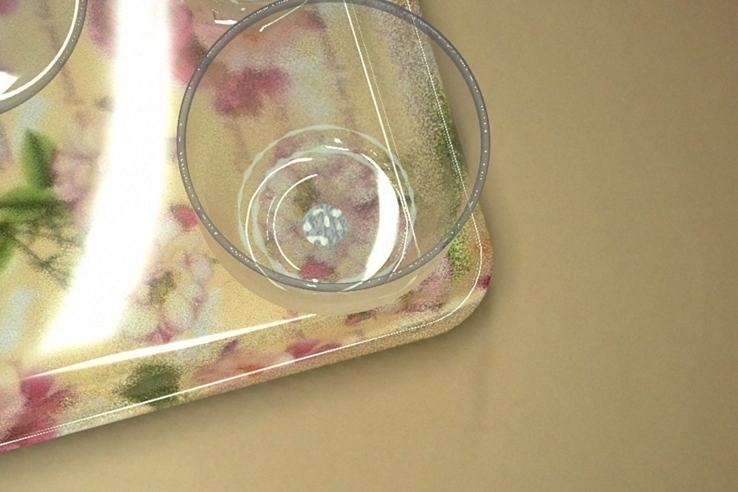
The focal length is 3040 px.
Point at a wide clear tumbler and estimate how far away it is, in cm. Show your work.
Location: (309, 171)
Endpoints: (177, 157), (489, 157)
Size in pixels = 489 - 177 = 312 px
True size: about 8.4 cm
Distance = focal length * true size / size in pixels = 3040 * 8.4 / 312 = 81.8 cm
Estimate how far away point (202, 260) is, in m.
0.900
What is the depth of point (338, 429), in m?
0.892
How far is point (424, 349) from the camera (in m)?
0.898
